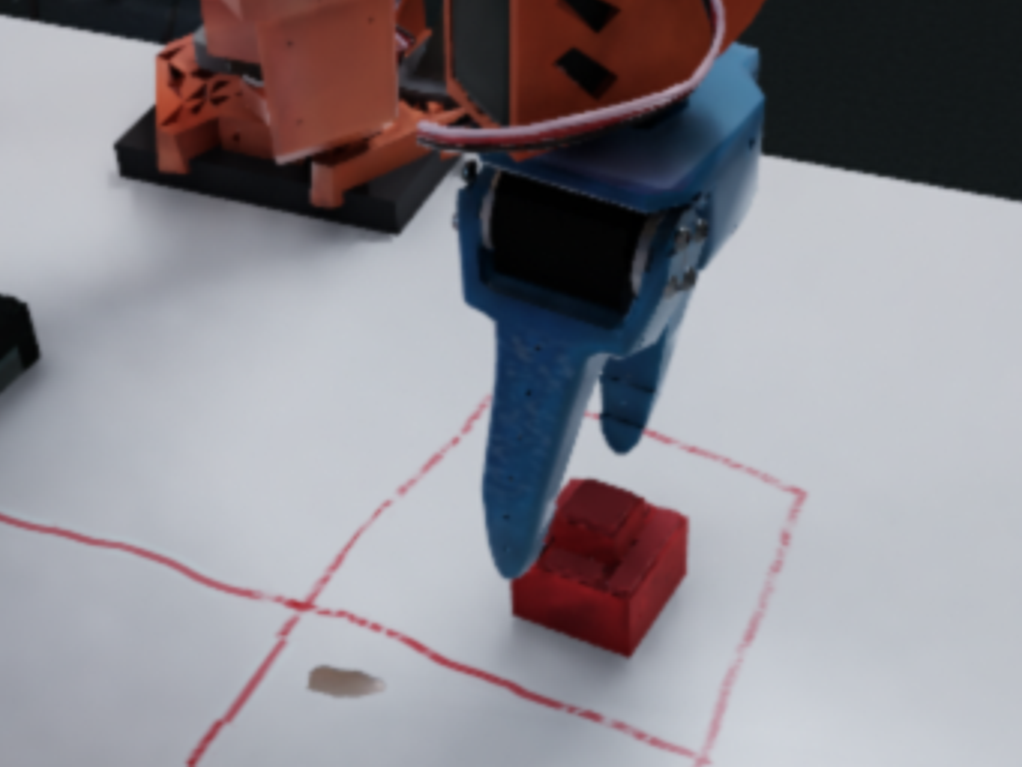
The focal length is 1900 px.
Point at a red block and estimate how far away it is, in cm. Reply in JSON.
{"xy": [594, 585], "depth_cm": 43.9}
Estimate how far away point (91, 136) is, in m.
0.632
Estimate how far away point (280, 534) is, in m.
0.485
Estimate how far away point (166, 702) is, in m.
0.444
